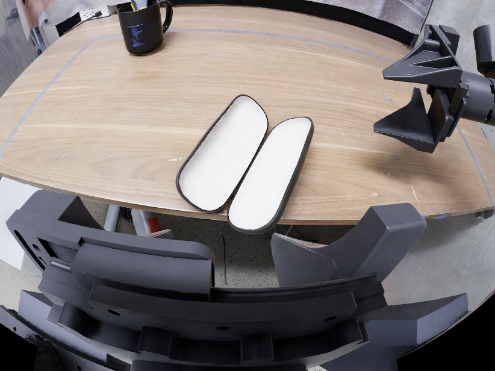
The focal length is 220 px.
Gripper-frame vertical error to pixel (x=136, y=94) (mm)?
50 mm up

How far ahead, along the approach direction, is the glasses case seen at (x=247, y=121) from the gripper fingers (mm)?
170 mm

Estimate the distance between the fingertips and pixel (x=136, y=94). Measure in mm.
294 mm

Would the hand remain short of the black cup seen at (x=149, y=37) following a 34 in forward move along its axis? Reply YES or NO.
NO

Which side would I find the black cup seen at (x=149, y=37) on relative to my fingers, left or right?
left

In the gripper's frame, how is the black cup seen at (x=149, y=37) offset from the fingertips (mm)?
161 mm left, 151 mm up and 353 mm forward

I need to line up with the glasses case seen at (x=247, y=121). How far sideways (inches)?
1.2 in right

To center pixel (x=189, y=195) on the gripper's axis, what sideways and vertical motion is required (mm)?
36 mm left and 14 mm down

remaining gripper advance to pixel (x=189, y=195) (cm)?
6.6 cm

